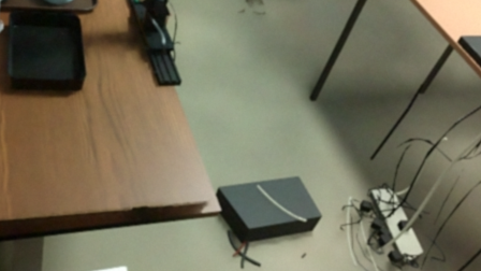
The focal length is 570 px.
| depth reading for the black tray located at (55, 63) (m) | 1.46 |
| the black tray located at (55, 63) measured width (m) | 0.19 |
